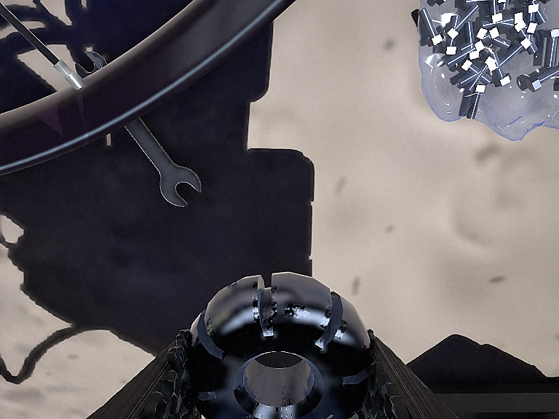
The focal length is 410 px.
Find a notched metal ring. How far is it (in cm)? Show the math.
Pixel: (224, 329)
Endpoints: (186, 345), (370, 345)
Apparent size = 370 - 186 = 184 px
Actual size ≈ 3.6 cm
Distance = focal length · actual size / apparent size = 410 · 3.6 / 184 = 8.0 cm
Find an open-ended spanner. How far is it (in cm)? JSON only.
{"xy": [172, 170], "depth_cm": 16.1}
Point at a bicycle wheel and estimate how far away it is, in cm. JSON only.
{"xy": [193, 41], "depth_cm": 10.5}
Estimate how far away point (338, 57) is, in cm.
14.4
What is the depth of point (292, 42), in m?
0.143
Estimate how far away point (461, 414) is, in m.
0.181
